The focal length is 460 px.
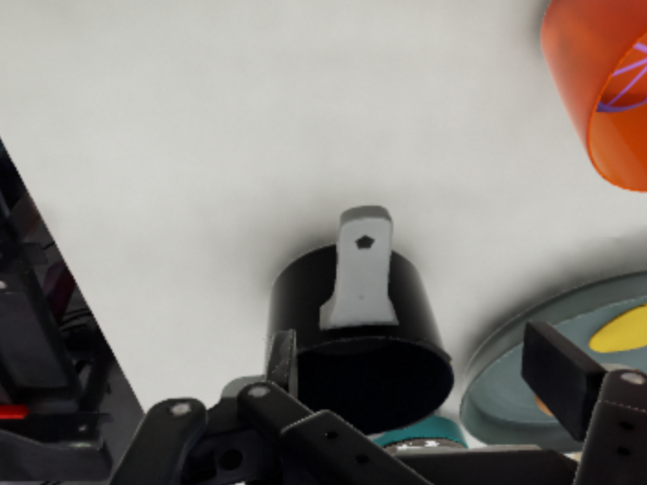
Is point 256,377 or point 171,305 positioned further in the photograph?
point 171,305

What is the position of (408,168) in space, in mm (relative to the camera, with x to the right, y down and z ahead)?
(47, -40, 263)

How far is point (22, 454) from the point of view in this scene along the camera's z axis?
485 millimetres

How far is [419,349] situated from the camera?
31.8cm

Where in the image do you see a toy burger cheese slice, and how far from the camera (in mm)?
[624, 337], 369 mm

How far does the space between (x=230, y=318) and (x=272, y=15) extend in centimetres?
21.2

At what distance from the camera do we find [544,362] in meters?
0.144

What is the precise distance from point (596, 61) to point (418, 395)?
22.0cm

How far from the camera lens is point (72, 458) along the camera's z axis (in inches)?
19.62

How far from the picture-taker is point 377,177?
0.266 m

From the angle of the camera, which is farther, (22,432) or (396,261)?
(22,432)

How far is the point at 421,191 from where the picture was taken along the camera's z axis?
275 millimetres

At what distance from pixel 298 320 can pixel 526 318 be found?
17.8 cm

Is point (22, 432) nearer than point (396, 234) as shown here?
No

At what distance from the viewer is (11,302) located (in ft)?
1.071

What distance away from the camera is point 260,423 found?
0.333ft

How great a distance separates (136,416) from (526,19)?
1486 mm

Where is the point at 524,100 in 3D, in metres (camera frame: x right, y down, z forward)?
(0.101, -0.070, 0.240)
